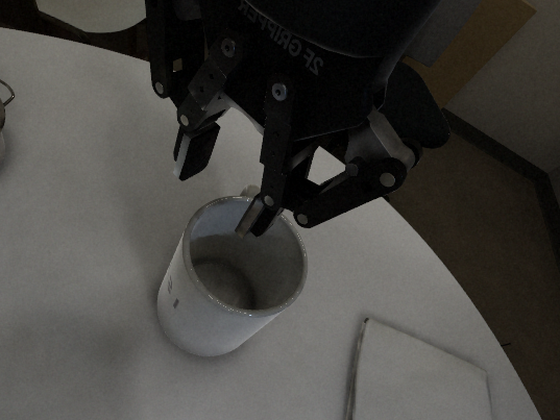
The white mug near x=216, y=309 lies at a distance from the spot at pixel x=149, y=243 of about 130mm.
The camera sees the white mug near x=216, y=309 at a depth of 199mm.
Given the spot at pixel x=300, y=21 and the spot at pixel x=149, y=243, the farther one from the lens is the spot at pixel x=149, y=243.
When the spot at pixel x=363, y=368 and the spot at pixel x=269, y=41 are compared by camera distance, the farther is the spot at pixel x=363, y=368.
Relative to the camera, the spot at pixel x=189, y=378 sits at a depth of 260mm.
